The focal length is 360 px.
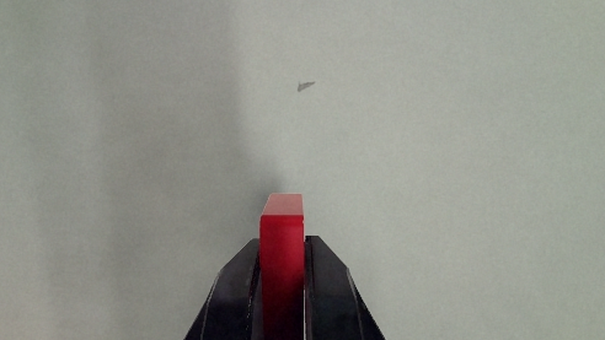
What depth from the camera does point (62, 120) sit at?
0.13 m

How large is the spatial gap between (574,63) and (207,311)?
158mm

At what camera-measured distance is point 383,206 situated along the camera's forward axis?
0.14 meters

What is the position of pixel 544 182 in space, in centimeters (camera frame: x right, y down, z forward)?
(9.4, 0.5, 14.3)

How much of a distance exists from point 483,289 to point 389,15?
113mm

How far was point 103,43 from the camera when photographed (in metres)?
0.13

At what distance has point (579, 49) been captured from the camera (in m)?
0.14

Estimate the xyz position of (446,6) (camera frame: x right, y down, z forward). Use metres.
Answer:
(0.054, -0.061, 0.137)

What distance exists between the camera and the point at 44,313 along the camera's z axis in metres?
0.14

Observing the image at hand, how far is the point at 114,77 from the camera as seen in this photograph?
133 mm

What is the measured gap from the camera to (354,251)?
0.14 m

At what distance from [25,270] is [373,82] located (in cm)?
14.9

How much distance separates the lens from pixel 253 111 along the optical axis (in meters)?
0.14

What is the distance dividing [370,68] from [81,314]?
145 mm

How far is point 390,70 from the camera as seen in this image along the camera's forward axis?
13.7cm

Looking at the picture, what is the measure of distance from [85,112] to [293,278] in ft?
0.35

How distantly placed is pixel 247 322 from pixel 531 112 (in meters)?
0.14

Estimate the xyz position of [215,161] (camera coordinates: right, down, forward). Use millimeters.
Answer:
(-33, -3, 137)
